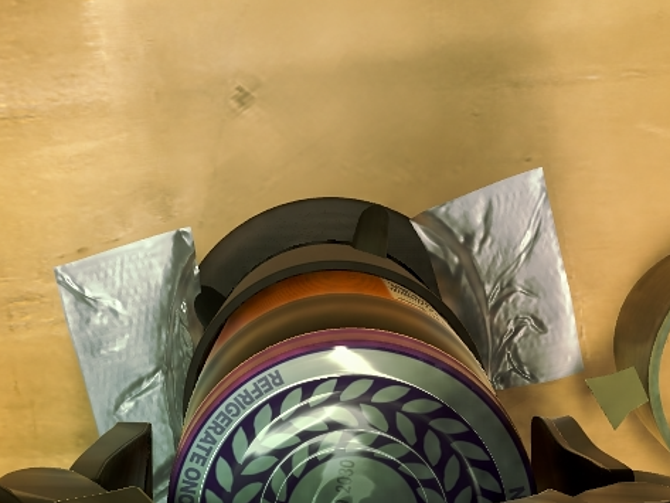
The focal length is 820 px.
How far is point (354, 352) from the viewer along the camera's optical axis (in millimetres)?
141

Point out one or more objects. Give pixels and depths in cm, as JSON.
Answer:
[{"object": "tape roll", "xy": [632, 373], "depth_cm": 25.7}]

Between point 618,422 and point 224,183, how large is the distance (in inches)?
5.69

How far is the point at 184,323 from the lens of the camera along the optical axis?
27.0 centimetres

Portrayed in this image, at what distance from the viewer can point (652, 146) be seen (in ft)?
0.905

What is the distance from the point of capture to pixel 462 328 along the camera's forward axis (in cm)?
21.1

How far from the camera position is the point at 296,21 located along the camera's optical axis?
0.876 feet

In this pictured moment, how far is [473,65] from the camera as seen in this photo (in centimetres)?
27.1

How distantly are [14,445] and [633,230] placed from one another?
221mm

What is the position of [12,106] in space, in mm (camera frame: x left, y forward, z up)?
(106, 266, 47)

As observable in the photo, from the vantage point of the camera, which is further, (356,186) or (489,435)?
(356,186)

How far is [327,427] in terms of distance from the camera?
14.4 cm

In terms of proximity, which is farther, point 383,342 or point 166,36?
point 166,36

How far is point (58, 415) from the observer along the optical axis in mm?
278

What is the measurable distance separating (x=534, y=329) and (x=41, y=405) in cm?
16.9

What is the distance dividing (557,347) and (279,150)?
115 mm

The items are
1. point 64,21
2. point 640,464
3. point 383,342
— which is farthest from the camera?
point 640,464

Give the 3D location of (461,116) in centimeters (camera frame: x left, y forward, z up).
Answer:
(-4.1, 27.2, 4.4)
